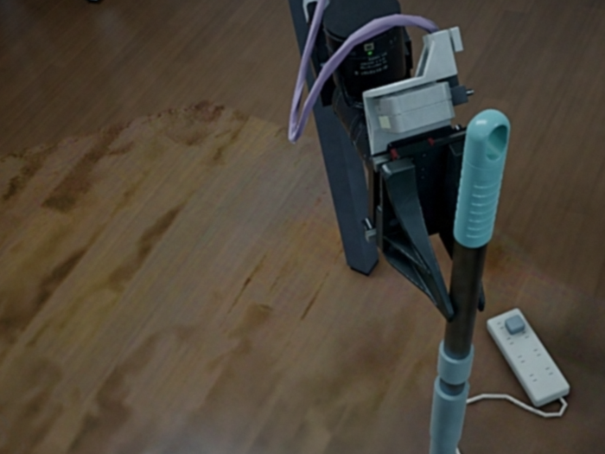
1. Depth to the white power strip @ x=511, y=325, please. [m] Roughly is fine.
Its depth is about 1.5m.
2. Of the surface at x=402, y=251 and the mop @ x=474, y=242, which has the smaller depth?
I'd say the mop @ x=474, y=242.
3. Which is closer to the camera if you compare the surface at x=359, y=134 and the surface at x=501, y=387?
The surface at x=359, y=134, it seems.
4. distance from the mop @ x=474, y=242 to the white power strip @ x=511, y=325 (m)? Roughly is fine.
My estimate is 1.1m.
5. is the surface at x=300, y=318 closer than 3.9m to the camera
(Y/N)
Y
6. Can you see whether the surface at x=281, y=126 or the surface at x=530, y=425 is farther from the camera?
I'd go with the surface at x=281, y=126.
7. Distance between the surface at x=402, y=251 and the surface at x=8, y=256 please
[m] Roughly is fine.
Straight line: 1.6m.
